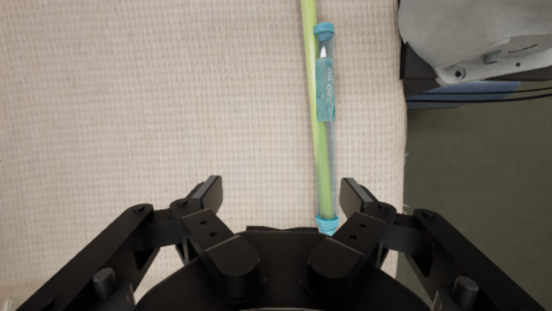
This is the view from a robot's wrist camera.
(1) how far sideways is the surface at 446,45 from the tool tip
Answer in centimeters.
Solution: Right: 19.8 cm
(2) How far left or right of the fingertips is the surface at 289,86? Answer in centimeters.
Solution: Right: 1.2 cm
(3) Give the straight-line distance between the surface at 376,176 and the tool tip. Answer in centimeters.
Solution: 21.1 cm
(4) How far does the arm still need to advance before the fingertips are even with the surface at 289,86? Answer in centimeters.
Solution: 17.2 cm
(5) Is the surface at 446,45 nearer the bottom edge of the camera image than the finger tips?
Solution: No
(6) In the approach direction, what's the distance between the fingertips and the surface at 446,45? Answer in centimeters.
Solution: 13.5 cm
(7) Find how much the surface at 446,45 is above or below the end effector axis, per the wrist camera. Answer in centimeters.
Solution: Up: 12.2 cm
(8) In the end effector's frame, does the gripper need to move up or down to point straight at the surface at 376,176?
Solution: Down
